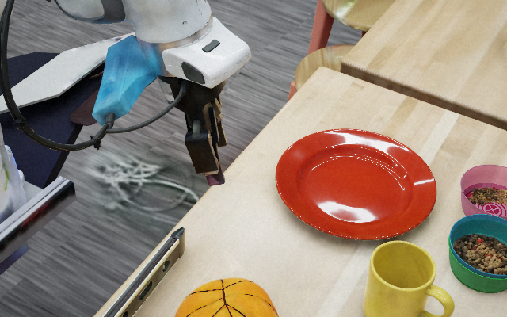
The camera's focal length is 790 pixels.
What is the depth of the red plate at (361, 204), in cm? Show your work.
Actual span ~ 25.7 cm
Opposite edges: (275, 173), (436, 195)
Span in the image = sqrt((436 - 275)**2 + (195 - 173)**2) = 162 px
Depth = focal length * actual span / span in the image = 790 * 25.7 / 162 = 125.3 cm
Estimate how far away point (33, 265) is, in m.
2.366
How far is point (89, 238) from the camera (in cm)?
245.2
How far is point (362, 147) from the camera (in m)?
1.351
